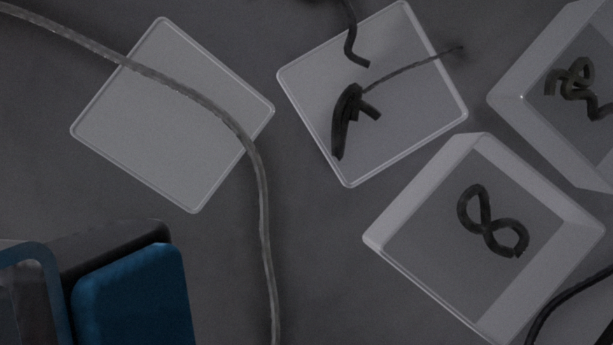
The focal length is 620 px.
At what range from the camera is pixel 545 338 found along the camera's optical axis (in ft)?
0.825

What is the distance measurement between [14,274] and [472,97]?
20.0cm

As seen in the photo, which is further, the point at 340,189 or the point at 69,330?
the point at 340,189

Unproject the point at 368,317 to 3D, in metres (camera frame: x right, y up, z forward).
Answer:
(0.024, -0.057, 0.241)

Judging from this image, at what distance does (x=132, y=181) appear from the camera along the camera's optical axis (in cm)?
22.5

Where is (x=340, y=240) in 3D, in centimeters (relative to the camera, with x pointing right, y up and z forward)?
(1.3, -2.6, 23.7)

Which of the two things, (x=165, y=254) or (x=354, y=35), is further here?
(x=354, y=35)

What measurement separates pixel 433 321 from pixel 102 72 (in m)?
0.158

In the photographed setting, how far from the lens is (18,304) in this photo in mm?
75

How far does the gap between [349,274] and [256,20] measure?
103 millimetres

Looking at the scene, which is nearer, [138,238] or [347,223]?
[138,238]

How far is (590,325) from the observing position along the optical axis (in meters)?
0.254

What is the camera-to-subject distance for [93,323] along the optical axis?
7.4cm

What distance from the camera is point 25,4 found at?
217mm

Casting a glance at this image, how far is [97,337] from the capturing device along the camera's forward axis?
0.074 meters

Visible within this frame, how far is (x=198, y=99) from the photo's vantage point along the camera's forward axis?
205 millimetres

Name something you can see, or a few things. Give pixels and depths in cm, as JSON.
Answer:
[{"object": "whitish-grey cable", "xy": [161, 79], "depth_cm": 20.4}, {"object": "dark grey hooked trinket", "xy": [342, 118], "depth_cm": 22.8}]

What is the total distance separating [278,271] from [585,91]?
13.8 centimetres
